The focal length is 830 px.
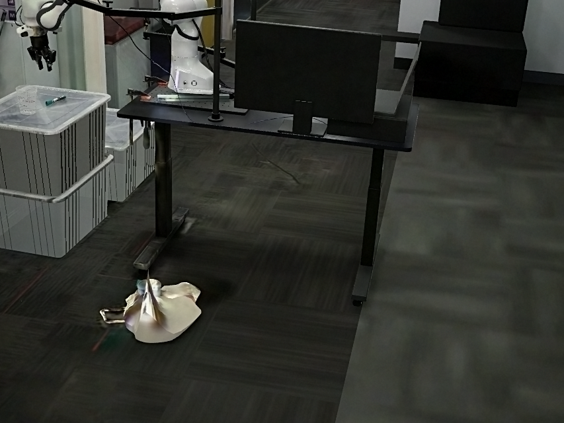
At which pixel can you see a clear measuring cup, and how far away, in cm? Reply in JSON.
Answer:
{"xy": [28, 100], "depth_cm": 369.3}

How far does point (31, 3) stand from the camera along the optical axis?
3.567m

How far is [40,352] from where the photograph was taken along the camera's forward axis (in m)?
3.136

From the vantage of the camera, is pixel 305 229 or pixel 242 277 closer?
pixel 242 277

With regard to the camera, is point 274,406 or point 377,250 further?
point 377,250

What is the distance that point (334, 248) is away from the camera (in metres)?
4.006

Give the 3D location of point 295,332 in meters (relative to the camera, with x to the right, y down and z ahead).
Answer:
(0.053, 0.486, 3.326)

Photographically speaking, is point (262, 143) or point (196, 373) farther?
point (262, 143)

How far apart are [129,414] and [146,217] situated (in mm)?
1552

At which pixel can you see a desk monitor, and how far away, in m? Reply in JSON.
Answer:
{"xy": [279, 81], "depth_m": 3.188}

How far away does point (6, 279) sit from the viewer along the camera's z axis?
3607mm

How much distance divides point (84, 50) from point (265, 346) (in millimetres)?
2335

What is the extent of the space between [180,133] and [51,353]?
2458mm

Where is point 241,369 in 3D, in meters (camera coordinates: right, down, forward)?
(-0.150, 0.587, 3.092)

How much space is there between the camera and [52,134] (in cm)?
350.8

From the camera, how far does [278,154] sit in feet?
16.750

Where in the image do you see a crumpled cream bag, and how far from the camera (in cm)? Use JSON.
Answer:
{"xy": [162, 324], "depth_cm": 319.0}

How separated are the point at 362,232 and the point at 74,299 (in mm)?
1467

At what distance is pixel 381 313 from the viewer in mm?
3484

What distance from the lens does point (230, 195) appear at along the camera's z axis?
4516 millimetres
